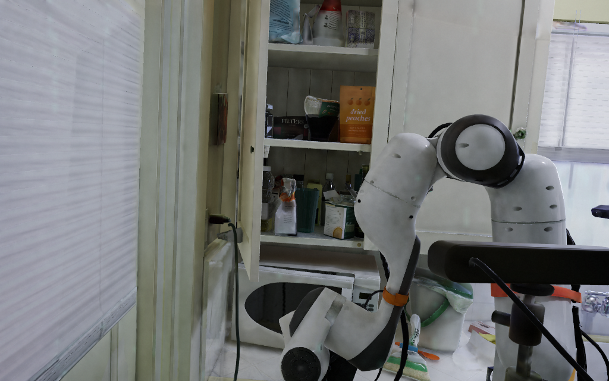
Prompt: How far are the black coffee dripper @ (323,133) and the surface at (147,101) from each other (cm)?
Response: 62.3 centimeters

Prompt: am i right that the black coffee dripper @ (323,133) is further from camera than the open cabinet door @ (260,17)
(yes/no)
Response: Yes

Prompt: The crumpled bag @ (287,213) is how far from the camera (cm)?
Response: 137.6 centimeters

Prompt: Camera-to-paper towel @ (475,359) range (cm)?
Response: 139.2 centimeters

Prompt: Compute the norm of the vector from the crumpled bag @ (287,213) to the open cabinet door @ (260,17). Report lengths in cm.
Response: 64.1 centimeters

